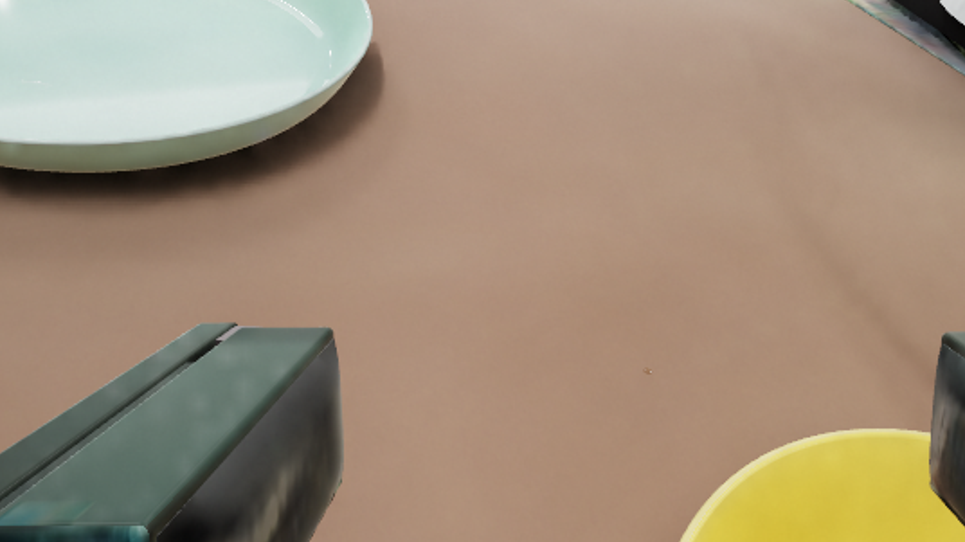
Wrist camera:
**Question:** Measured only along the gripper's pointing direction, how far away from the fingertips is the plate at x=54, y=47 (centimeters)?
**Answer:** 23.0 cm more.

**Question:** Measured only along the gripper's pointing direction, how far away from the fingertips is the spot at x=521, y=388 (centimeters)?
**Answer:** 12.3 cm more.

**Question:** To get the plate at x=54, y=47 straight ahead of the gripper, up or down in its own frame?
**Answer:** Shift up.

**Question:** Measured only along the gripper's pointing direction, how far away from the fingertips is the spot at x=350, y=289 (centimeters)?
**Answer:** 14.7 cm more.

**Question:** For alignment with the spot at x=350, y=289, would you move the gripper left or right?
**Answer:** Left, no doubt.

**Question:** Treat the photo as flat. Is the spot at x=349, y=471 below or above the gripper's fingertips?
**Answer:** The spot at x=349, y=471 appears below the gripper's fingertips in the photo.

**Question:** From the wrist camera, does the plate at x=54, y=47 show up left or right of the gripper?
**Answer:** Left, judging by the image.

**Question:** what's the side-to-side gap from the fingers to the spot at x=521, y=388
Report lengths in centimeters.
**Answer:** Around 2.1 cm left.

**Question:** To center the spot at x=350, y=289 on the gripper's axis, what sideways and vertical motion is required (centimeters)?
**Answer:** Go 7.2 cm left and 2.2 cm down.

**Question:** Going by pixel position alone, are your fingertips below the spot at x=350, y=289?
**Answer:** Yes.

